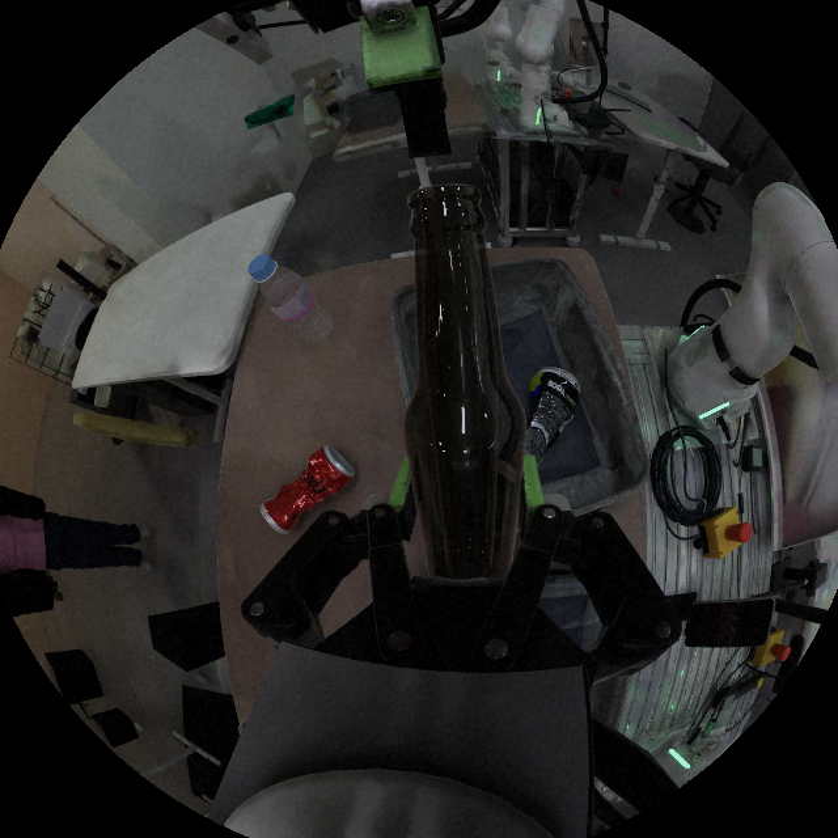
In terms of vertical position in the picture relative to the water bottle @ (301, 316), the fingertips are further down.
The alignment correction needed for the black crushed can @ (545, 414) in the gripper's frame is 3.1 inches right and 1.6 inches down.
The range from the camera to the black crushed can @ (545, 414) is 11.8 inches.
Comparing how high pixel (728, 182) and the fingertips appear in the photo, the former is higher.
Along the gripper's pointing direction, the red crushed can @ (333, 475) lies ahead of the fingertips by 4.5 inches.
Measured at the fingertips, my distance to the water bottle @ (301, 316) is 12.5 inches.
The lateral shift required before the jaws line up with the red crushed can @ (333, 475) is 5.6 inches left.
